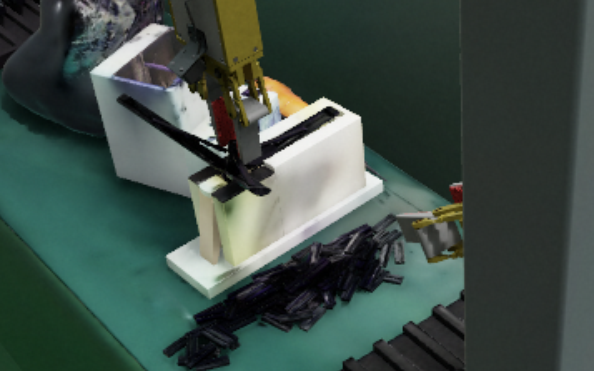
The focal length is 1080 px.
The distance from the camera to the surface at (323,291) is 43.2 in.
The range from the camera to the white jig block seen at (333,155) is 45.9 in.
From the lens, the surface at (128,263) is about 46.6 in away.
